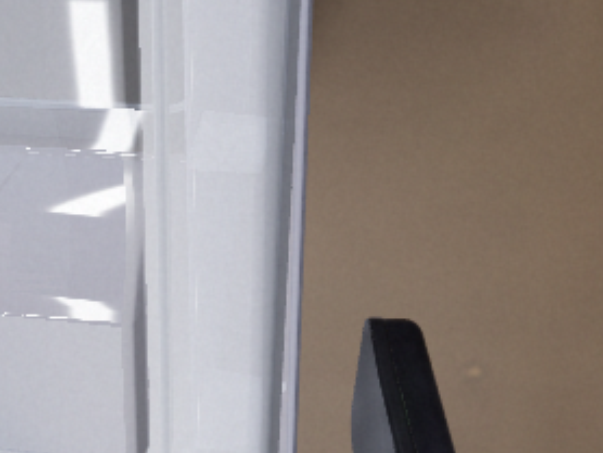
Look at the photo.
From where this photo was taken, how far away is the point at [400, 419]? around 0.098 metres
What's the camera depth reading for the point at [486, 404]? around 0.338 metres
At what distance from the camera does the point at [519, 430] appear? around 0.342 metres
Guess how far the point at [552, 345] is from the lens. around 0.326 metres
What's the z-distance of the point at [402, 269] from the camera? around 0.316 metres
